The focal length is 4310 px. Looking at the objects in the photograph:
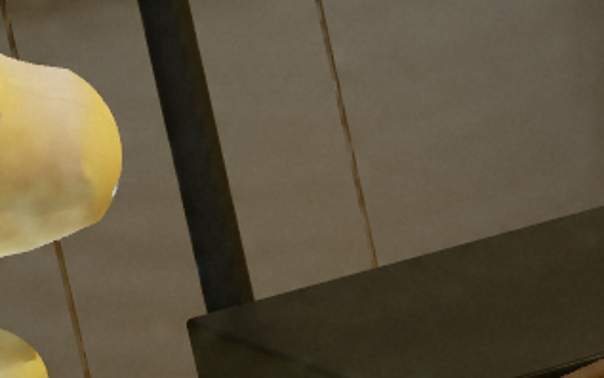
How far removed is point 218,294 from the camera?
291.9cm

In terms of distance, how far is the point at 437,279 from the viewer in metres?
2.806

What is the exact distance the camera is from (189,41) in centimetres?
289.8

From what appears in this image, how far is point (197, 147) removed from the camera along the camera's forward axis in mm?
2903

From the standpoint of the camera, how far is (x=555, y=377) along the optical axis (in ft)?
8.033

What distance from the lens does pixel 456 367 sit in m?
2.509

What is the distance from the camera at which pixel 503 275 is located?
9.080ft

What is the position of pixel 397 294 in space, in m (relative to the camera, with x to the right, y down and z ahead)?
(0.061, 0.068, 2.783)

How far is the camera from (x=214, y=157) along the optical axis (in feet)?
9.544

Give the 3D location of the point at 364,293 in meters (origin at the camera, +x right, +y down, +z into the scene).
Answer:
(0.041, 0.068, 2.816)

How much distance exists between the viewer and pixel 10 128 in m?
2.504
